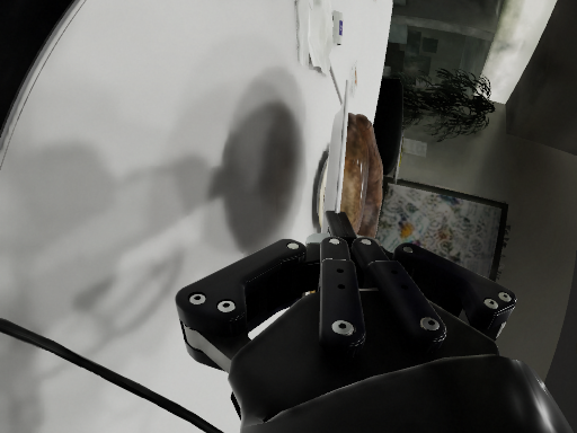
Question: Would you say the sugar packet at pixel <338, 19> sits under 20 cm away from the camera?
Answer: no

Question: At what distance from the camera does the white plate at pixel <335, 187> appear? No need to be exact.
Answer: Roughly 17 cm from the viewpoint.

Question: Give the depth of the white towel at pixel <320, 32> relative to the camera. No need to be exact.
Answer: Depth: 30 cm.

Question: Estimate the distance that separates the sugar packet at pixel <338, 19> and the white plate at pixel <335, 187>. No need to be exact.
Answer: Just about 31 cm.

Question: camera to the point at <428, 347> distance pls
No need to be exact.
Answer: I'd estimate 7 cm.

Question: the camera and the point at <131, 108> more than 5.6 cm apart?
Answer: yes

